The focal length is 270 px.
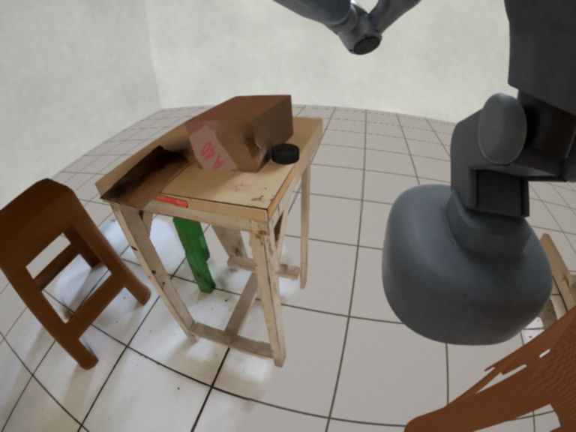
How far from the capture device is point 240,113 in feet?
1.164

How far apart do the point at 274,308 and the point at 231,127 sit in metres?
0.304

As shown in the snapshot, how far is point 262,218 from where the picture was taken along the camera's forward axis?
1.001ft

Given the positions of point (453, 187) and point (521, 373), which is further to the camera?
point (453, 187)

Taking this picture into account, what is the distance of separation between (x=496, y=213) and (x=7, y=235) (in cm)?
122.7

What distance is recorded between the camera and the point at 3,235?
1.220 ft

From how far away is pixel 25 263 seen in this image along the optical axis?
1.348ft

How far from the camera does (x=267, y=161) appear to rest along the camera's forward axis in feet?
1.256

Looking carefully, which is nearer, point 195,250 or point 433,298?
point 433,298

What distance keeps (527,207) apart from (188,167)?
802 mm

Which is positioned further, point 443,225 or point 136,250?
point 443,225

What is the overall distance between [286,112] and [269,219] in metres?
0.216

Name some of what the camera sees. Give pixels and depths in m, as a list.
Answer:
- dark brown flat slab (163, 169): 0.353 m
- light tan wooden stand (266, 218): 0.303 m
- short black cylinder (289, 156): 0.364 m
- brown stool (37, 211): 0.447 m
- cardboard box (241, 138): 0.341 m

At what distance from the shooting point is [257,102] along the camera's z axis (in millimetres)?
403

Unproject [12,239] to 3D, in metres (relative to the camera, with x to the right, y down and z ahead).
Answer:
(-0.638, 0.055, 0.378)

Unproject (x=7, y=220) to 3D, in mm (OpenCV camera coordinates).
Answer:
(-737, 11, 423)

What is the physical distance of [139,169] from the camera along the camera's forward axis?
1.170 ft

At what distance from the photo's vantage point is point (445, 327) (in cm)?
53.3
